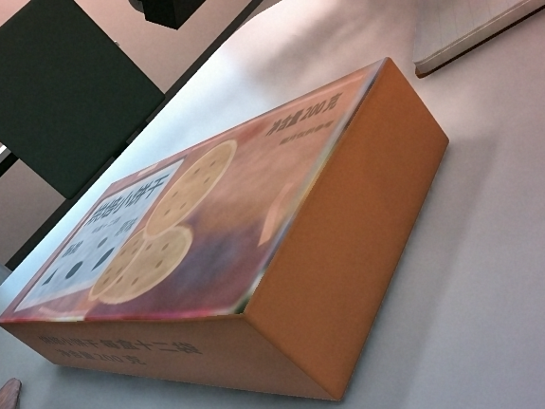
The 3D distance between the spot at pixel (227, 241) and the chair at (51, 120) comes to 1.6 m.
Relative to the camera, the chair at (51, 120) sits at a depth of 1.7 m.
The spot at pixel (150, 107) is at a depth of 1.8 m.
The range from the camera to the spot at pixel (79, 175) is 1.7 m.
